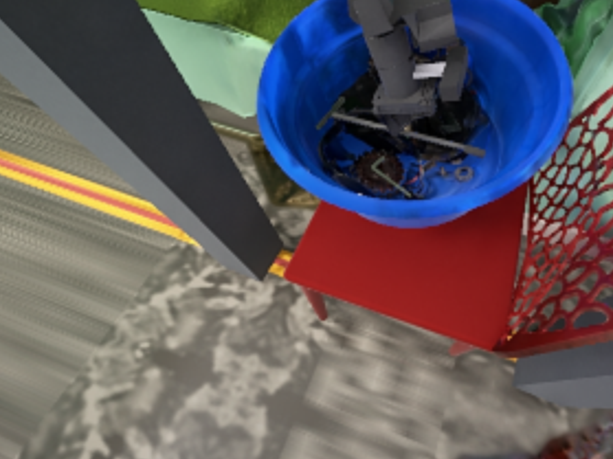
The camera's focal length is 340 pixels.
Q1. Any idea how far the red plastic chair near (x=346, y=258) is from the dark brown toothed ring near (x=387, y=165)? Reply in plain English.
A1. Estimated: 21 cm.

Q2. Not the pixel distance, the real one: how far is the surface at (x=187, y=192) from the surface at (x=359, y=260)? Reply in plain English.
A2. About 35 cm.

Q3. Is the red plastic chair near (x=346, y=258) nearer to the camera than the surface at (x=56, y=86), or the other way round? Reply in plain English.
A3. The closer one is the surface at (x=56, y=86).

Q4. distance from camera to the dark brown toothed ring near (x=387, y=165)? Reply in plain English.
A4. Around 69 cm.

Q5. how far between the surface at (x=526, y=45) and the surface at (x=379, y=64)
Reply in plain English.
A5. Somewhere around 29 cm.

